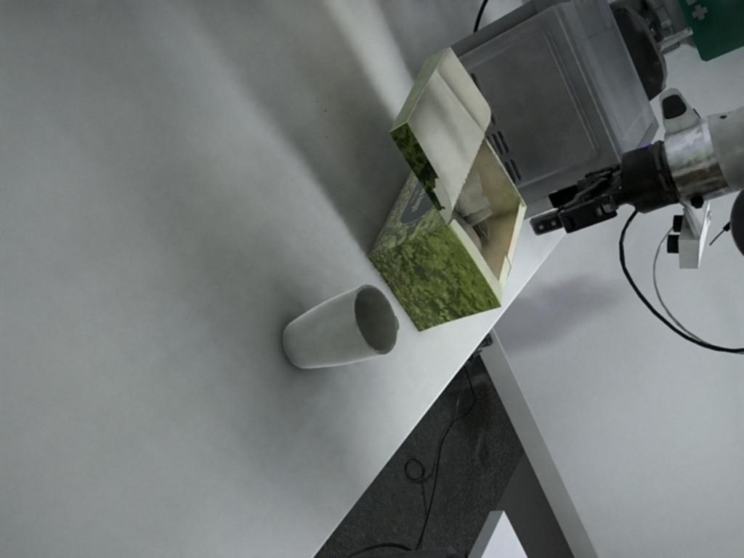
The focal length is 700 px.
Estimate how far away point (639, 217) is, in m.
2.548
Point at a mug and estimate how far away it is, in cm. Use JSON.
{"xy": [329, 341], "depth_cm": 67.1}
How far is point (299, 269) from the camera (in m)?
0.774
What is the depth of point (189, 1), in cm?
76.3
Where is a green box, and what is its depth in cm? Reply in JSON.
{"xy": [443, 134], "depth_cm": 90.1}
